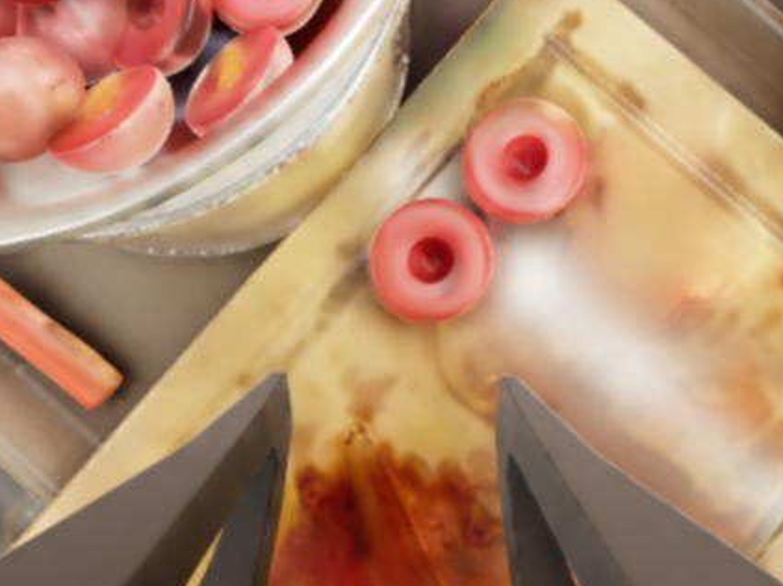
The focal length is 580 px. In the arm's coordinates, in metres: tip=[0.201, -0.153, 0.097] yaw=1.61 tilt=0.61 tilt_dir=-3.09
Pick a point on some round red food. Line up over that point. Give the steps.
Round red food: pixel (423, 277)
Going straight down, the gripper lands at: (398, 370)
Offset right in the image ≈ 0.007 m
Offset up in the image ≈ 0.028 m
Image right, in the arm's axes = (cos(yaw), sin(yaw)) = (cos(1.61), sin(1.61)) = (-0.039, 0.999)
Image up, in the arm's axes = (-sin(yaw), cos(yaw)) = (-0.999, -0.039)
Move = offset right × image right + offset up × image up = 0.007 × (-0.039, 0.999) + 0.028 × (-0.999, -0.039) = (-0.028, 0.006) m
Goal = tip + move = (0.201, -0.153) + (-0.028, 0.006) = (0.173, -0.147) m
Length of the move = √((-0.028)² + 0.006²) = 0.029 m
Lined up before the move (within 0.02 m)? 0.029 ≥ 0.02, so no
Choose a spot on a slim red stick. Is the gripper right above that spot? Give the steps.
Slim red stick: pixel (0, 314)
Going straight down, the gripper lands at: (398, 370)
Offset right in the image ≈ -0.134 m
Offset up in the image ≈ 0.014 m
Image right, in the arm's axes = (cos(yaw), sin(yaw)) = (cos(1.61), sin(1.61)) = (-0.039, 0.999)
Image up, in the arm's axes = (-sin(yaw), cos(yaw)) = (-0.999, -0.039)
Move = offset right × image right + offset up × image up = -0.134 × (-0.039, 0.999) + 0.014 × (-0.999, -0.039) = (-0.009, -0.134) m
Goal = tip + move = (0.201, -0.153) + (-0.009, -0.134) = (0.192, -0.287) m
Length of the move = √((-0.009)² + (-0.134)²) = 0.134 m
Lined up (within 0.02 m)? 0.134 ≥ 0.02, so no
